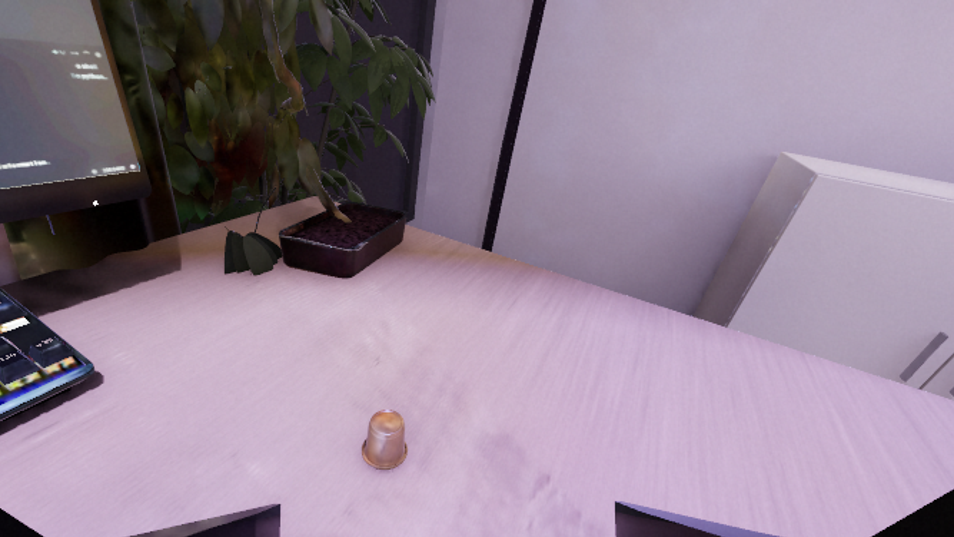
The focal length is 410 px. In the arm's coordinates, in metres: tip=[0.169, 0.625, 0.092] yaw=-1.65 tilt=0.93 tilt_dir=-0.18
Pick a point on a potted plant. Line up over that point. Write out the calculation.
Potted plant: pixel (308, 242)
Where the gripper would land: below the image
Gap right in the image ~ -0.136 m
Gap up in the image ~ 0.360 m
Image right, in the arm's axes = (cos(yaw), sin(yaw)) = (cos(-1.65), sin(-1.65)) = (-0.079, -0.997)
Image up, in the arm's axes = (-sin(yaw), cos(yaw)) = (0.997, -0.079)
Move = gap right * image right + gap up * image up = -0.136 * (-0.079, -0.997) + 0.360 * (0.997, -0.079) = (0.370, 0.107) m
Goal = tip + move = (0.169, 0.625) + (0.370, 0.107) = (0.539, 0.732) m
Distance to move = sqrt(0.370**2 + 0.107**2) = 0.385 m
Lined up before moving (within 0.02 m)? 0.385 >= 0.02, so no
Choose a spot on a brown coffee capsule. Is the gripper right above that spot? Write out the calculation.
Brown coffee capsule: pixel (386, 441)
Where the gripper would land: below the image
Gap right in the image ~ -0.022 m
Gap up in the image ~ 0.111 m
Image right, in the arm's axes = (cos(yaw), sin(yaw)) = (cos(-1.65), sin(-1.65)) = (-0.079, -0.997)
Image up, in the arm's axes = (-sin(yaw), cos(yaw)) = (0.997, -0.079)
Move = gap right * image right + gap up * image up = -0.022 * (-0.079, -0.997) + 0.111 * (0.997, -0.079) = (0.112, 0.013) m
Goal = tip + move = (0.169, 0.625) + (0.112, 0.013) = (0.281, 0.638) m
Distance to move = sqrt(0.112**2 + 0.013**2) = 0.113 m
Lined up (within 0.02 m)? 0.113 >= 0.02, so no
